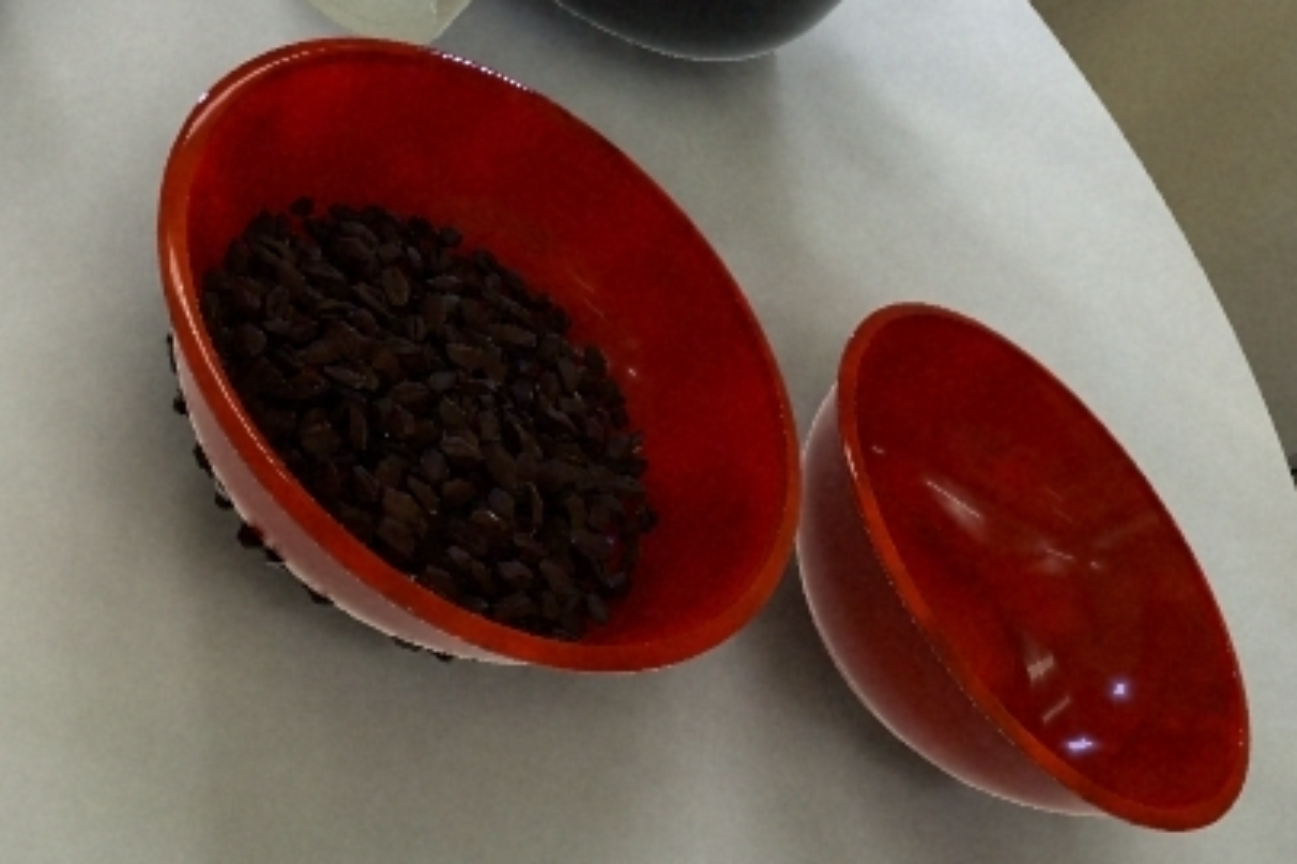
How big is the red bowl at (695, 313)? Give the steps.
True span ≈ 15.4 cm
Opposite edges: (199, 102), (731, 635)
Apparent span = sqrt((731 - 199)^2 + (635 - 102)^2) = 753 px
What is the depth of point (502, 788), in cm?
27.3
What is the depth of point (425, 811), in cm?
25.9
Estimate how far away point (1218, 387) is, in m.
0.672
